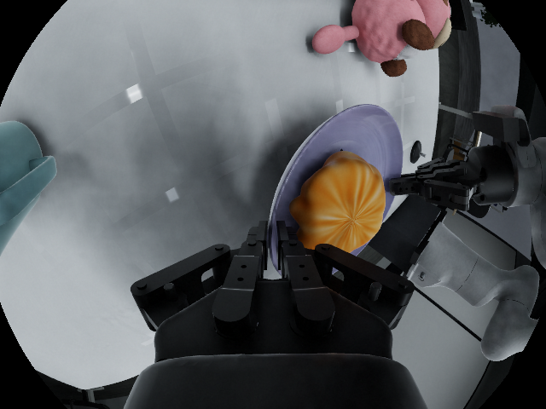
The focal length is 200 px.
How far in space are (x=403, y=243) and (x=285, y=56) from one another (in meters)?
0.455

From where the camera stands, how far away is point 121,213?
0.135 metres

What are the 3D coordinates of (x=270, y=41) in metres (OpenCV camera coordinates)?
(-0.003, -0.141, 0.132)

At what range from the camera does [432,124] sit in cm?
38.2

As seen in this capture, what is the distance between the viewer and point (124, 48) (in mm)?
81

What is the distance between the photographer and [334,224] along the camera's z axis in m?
0.158

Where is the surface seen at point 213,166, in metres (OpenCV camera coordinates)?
(-0.051, -0.033, 0.164)

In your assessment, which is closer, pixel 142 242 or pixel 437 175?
pixel 142 242

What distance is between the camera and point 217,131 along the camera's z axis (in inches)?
5.96

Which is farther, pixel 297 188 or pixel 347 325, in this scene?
pixel 297 188

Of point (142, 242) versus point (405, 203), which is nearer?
point (142, 242)

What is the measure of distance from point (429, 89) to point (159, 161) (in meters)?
0.537

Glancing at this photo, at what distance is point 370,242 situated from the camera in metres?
0.532

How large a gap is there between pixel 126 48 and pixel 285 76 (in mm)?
136

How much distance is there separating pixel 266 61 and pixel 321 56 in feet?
0.214

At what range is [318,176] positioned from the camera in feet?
0.459

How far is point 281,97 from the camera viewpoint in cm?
16.5
